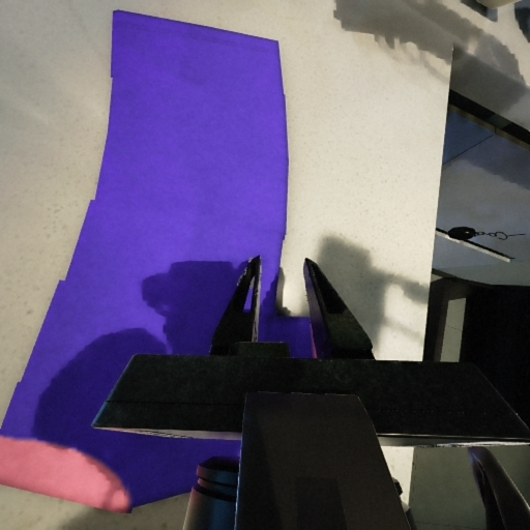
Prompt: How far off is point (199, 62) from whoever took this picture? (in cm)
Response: About 15.9 cm.

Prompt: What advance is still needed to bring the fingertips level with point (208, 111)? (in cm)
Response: About 11.5 cm.

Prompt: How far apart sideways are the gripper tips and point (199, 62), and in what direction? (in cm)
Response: Left 8.2 cm.

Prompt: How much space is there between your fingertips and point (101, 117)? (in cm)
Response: About 20.7 cm.

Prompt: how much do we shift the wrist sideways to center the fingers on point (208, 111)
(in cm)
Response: Left 7.0 cm.

